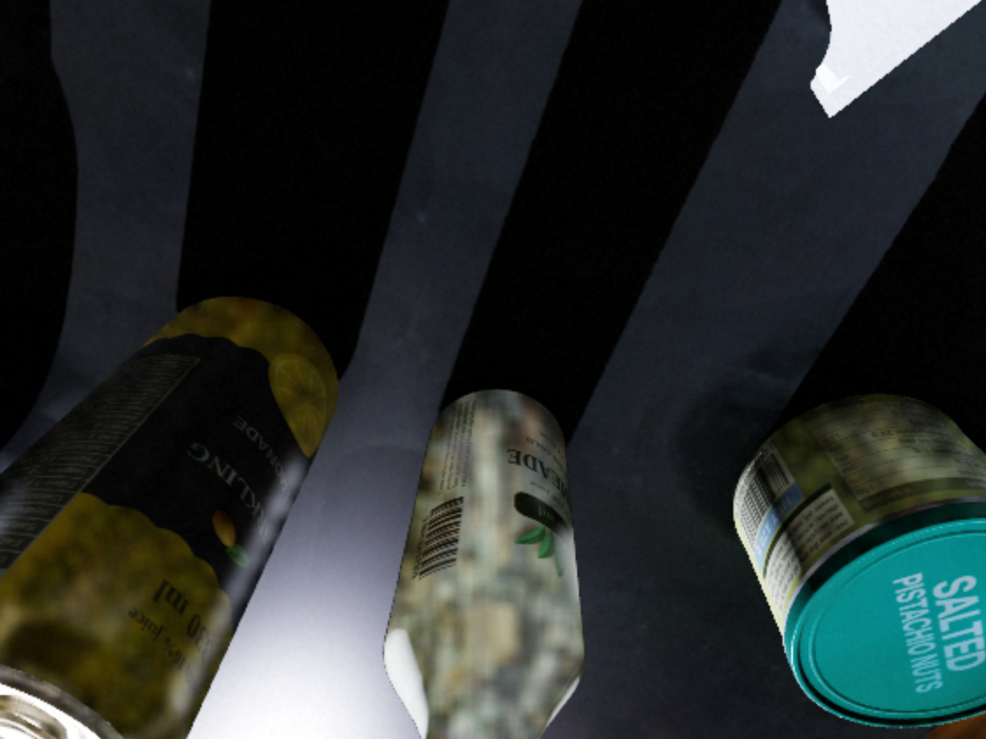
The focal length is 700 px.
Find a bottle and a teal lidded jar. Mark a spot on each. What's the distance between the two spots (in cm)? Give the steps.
Bottle: pixel (513, 641), depth ≈ 14.9 cm
Teal lidded jar: pixel (802, 481), depth ≈ 22.1 cm
Gap across the image ≈ 9.5 cm
Depth gap = 22.1 - 14.9 = 7.2 cm
Distance = √(gap across the image² + depth gap²) = √(9.5² + 7.2²) = 11.9 cm
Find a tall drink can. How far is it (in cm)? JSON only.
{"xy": [28, 657], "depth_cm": 10.3}
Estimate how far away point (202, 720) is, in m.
0.327
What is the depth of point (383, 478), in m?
0.256
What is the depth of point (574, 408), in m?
0.241
